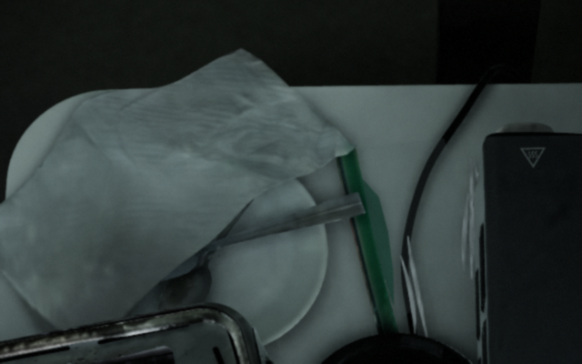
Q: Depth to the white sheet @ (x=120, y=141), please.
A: 1.65 m
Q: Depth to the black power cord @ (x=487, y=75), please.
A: 1.68 m
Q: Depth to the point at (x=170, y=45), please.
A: 2.56 m
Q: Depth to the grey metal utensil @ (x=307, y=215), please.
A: 1.62 m
